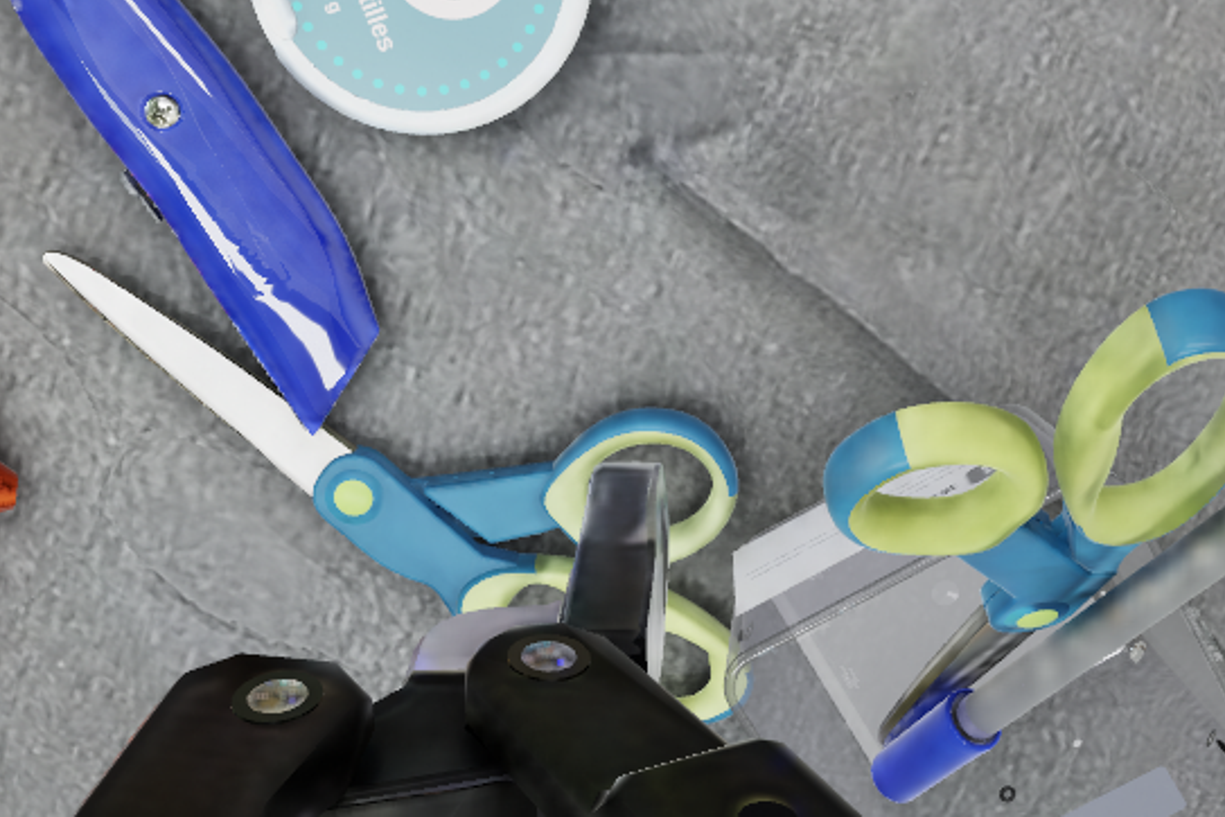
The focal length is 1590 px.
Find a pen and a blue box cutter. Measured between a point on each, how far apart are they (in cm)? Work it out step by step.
Pen: at (1023, 687), depth ≈ 37.5 cm
Blue box cutter: at (262, 226), depth ≈ 37.8 cm
Gap in the image plane ≈ 21.0 cm
Depth gap = 37.8 - 37.5 = 0.3 cm
Distance = √(gap in the image plane² + depth gap²) = √(21.0² + 0.3²) = 21.0 cm
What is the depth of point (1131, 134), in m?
0.396
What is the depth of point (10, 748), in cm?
42.6
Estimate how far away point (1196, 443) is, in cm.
31.8
